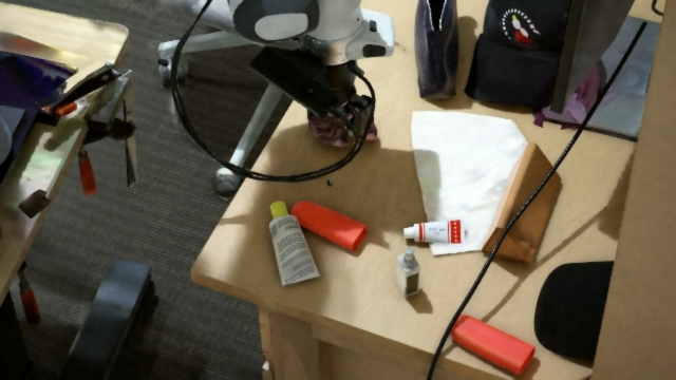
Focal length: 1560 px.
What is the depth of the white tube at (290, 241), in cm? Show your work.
Actual size: about 9.7 cm
Edges: (284, 215), (300, 280)
Size in pixels = sqrt((300 - 284)^2 + (280 - 215)^2) = 67 px
Distance from the camera = focal length * actual size / size in pixels = 1560 * 9.7 / 67 = 225.9 cm
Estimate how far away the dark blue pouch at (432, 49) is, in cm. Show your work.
Actual size: about 7.0 cm
Edges: (414, 49), (459, 49)
Size in pixels = 459 - 414 = 45 px
Distance from the camera = focal length * actual size / size in pixels = 1560 * 7.0 / 45 = 242.7 cm
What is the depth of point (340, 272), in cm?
213.0
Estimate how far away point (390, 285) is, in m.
2.115
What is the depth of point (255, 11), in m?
2.012
